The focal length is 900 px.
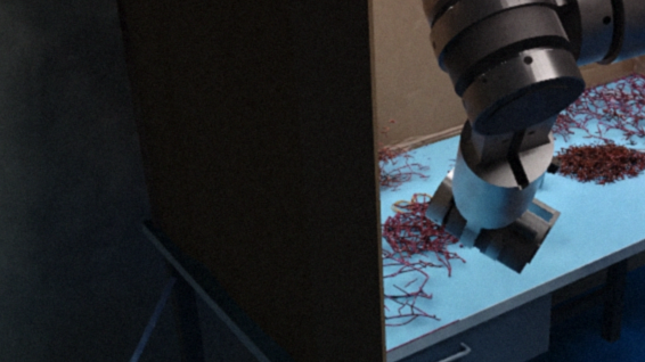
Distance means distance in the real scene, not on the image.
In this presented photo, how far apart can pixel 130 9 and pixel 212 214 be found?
1.118 ft

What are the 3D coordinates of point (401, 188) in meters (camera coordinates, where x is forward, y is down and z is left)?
(1.638, 0.013, -0.144)

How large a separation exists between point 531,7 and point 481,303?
60.1 centimetres

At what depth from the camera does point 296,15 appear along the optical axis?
92.5 cm

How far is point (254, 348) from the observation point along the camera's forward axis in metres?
1.244

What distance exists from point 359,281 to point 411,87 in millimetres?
844

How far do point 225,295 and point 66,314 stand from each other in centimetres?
54.0

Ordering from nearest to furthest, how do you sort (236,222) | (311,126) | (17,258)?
1. (311,126)
2. (236,222)
3. (17,258)

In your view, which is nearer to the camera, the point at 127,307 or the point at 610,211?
the point at 610,211

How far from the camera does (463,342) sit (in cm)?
130.1

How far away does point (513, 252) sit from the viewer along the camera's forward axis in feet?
3.746

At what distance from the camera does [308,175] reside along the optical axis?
3.308ft

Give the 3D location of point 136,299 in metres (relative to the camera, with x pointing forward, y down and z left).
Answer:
(1.828, 0.241, 0.377)

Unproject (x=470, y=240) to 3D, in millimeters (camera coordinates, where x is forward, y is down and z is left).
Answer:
(1161, 77, -191)

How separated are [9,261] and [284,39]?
0.924 meters

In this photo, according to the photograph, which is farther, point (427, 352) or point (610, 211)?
point (610, 211)

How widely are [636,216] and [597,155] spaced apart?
7.80 inches

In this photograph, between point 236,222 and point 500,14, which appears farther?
point 236,222

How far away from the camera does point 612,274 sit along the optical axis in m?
2.298

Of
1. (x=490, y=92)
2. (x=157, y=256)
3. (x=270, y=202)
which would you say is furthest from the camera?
(x=157, y=256)

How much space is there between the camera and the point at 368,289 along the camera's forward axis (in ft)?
3.139

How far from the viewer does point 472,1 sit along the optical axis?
795mm

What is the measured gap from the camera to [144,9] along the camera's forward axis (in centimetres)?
132.5
